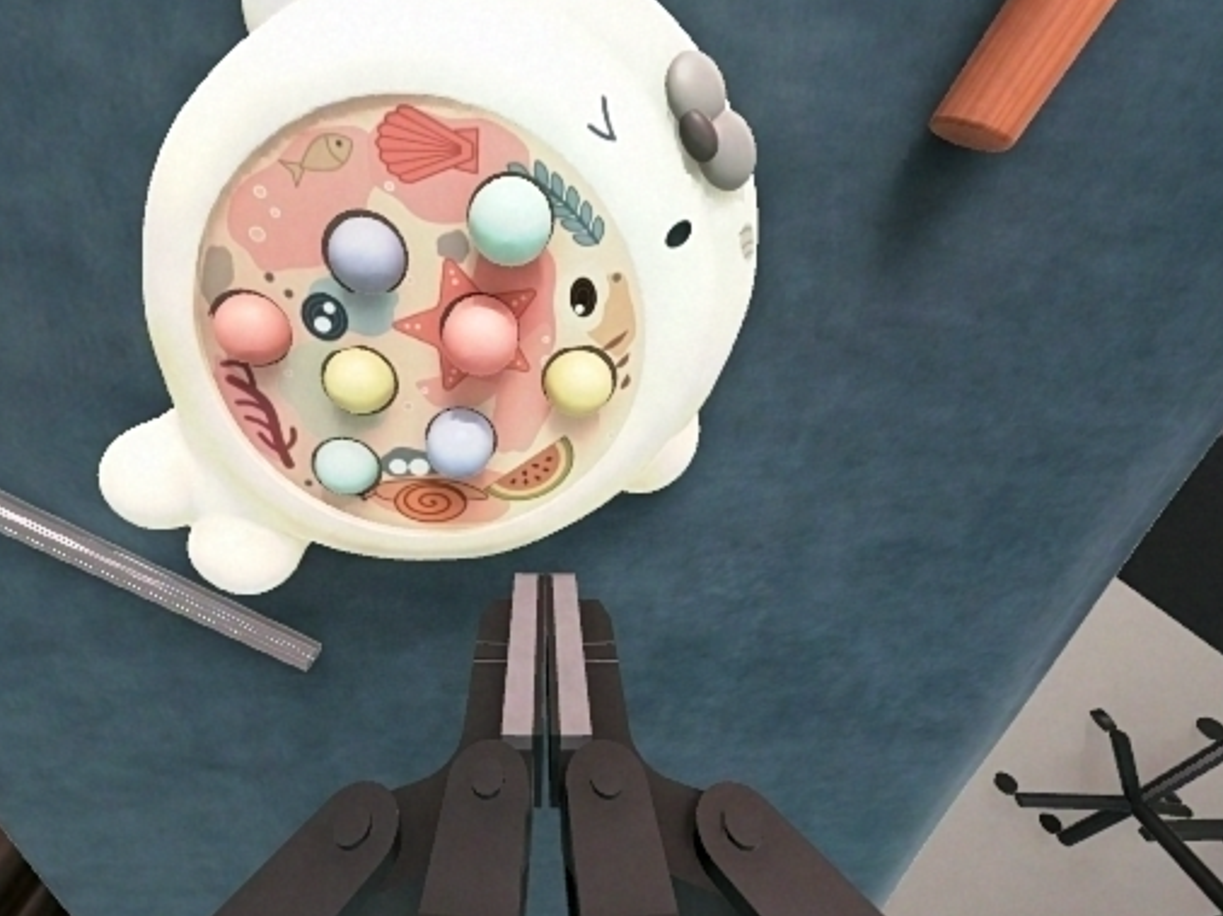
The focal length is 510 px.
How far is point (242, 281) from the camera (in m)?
0.152
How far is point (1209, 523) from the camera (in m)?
0.373
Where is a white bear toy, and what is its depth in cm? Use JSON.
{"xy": [494, 238], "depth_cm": 13.0}
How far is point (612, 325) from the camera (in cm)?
16.0
